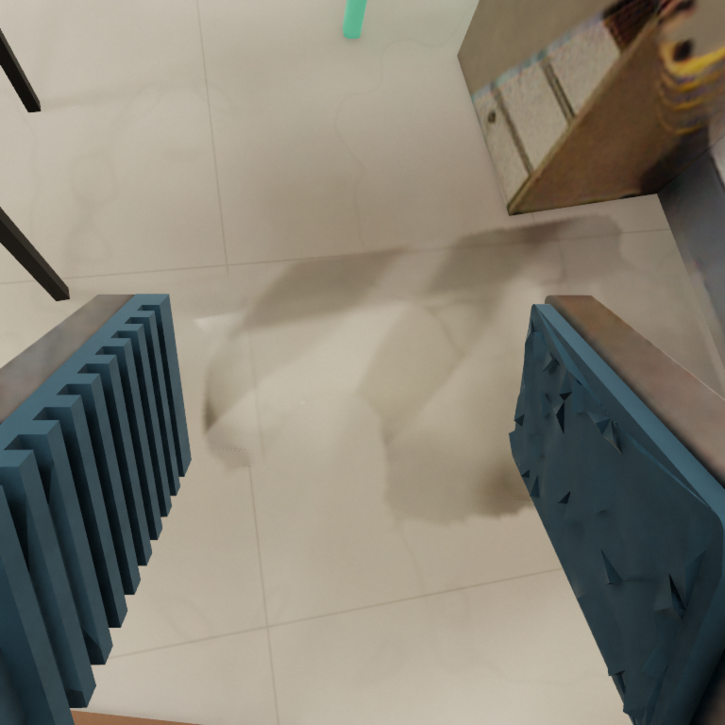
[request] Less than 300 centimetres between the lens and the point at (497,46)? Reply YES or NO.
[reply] YES
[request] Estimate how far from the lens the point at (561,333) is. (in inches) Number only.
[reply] 2.5
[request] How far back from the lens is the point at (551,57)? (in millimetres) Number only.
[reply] 929
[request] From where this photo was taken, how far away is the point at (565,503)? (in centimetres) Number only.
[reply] 6.1
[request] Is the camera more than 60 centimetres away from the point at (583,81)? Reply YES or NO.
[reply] YES
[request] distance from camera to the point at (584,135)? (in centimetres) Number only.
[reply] 92.6
